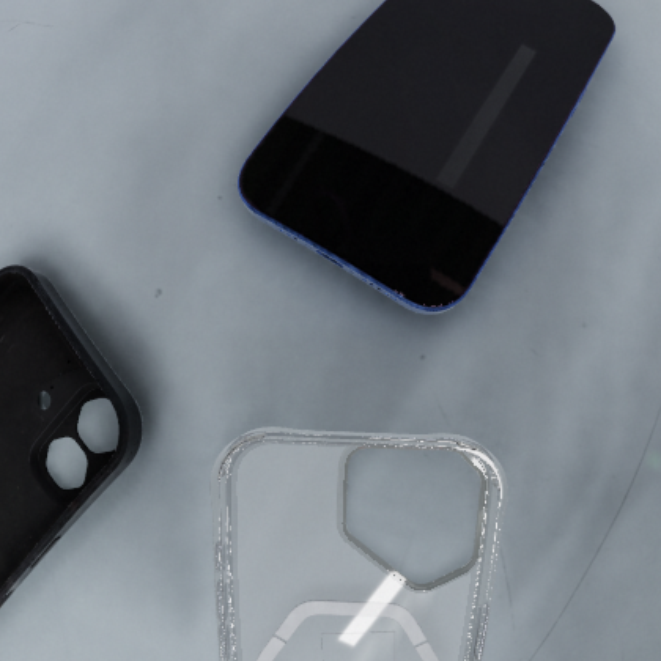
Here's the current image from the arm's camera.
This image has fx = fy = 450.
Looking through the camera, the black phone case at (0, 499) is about 11.5 centimeters away.
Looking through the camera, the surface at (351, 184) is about 11.7 centimeters away.
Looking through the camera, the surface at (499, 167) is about 11.6 centimeters away.
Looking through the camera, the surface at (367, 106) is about 12.0 centimeters away.
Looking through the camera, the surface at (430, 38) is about 12.2 centimeters away.
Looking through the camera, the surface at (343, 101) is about 12.0 centimeters away.
